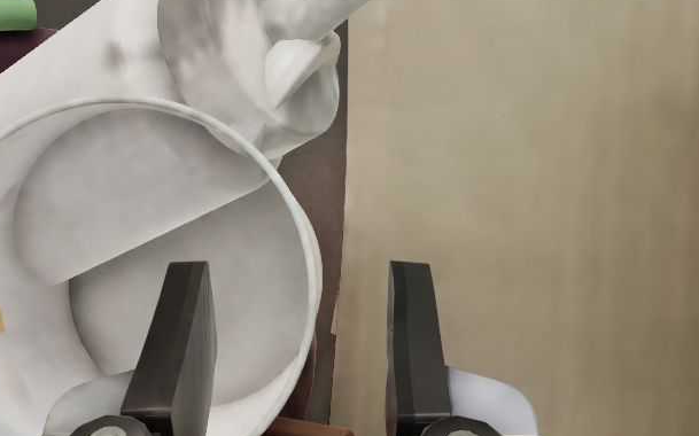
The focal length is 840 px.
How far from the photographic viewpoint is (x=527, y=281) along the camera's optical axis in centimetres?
33.8

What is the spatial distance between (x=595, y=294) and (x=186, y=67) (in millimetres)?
237

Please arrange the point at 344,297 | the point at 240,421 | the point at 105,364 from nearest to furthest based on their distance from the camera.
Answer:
the point at 240,421 → the point at 105,364 → the point at 344,297

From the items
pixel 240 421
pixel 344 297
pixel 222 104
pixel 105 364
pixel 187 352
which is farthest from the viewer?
pixel 344 297

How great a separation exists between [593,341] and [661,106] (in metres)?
0.103

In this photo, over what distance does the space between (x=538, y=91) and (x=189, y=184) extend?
8.39 inches

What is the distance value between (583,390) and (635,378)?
23 millimetres

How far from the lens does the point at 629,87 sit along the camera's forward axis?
350mm

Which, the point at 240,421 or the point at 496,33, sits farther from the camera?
the point at 496,33

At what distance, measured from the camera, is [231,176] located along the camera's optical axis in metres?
0.169

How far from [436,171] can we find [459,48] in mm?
51

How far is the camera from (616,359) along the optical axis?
34.3 centimetres

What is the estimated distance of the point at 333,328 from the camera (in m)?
0.324

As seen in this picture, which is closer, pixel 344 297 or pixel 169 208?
pixel 169 208

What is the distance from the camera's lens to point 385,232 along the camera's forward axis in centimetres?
32.8

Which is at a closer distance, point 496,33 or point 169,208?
point 169,208

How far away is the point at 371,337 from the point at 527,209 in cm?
8.2

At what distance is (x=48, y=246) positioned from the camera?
185 mm

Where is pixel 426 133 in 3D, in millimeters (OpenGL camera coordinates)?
(31, 33, -333)

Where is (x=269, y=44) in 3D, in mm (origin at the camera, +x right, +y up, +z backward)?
(-15, 33, -159)

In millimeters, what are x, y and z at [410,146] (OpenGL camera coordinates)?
(24, 28, -332)

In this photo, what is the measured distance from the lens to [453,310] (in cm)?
33.1

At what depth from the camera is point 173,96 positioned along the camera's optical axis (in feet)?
0.519
